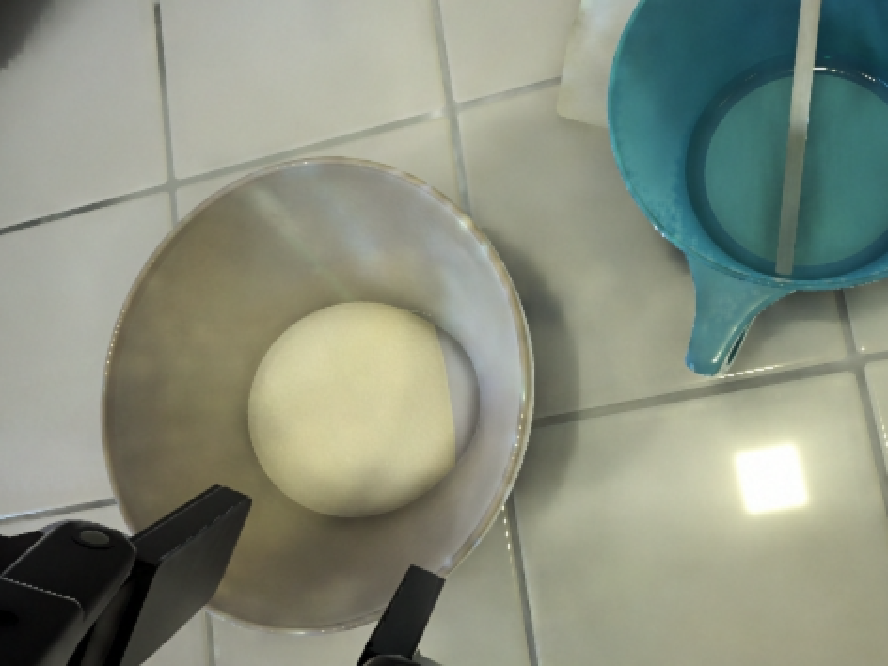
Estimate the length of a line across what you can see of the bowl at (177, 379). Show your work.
Actual span ≈ 12.4 cm
Opposite edges: (167, 235), (470, 554)
Apparent span = sqrt((470 - 167)^2 + (554 - 235)^2) = 440 px
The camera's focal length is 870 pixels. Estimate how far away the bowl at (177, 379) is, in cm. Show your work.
Depth = focal length * actual span / apparent span = 870 * 12.4 / 440 = 24.5 cm
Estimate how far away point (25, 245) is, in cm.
33.3
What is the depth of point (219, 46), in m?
0.32
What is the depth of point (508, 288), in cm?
21.7
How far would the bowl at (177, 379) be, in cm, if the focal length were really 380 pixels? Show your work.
Depth = focal length * actual span / apparent span = 380 * 12.4 / 440 = 10.7 cm
